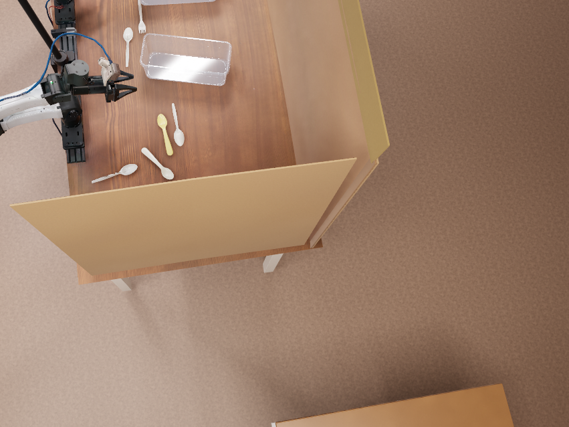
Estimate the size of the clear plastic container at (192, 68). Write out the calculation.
Real size ≈ 32.9 cm
Opposite edges: (141, 55), (229, 64)
Apparent size = √((229 − 141)² + (64 − 55)²) = 88 px
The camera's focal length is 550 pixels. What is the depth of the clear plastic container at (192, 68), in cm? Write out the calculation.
Distance = focal length × real size ÷ apparent size = 550 × 32.9 ÷ 88 = 205.6 cm
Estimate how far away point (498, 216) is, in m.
2.708
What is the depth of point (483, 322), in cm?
257.7
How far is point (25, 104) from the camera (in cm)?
170.9
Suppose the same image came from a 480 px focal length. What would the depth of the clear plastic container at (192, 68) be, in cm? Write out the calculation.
Distance = focal length × real size ÷ apparent size = 480 × 32.9 ÷ 88 = 179.5 cm
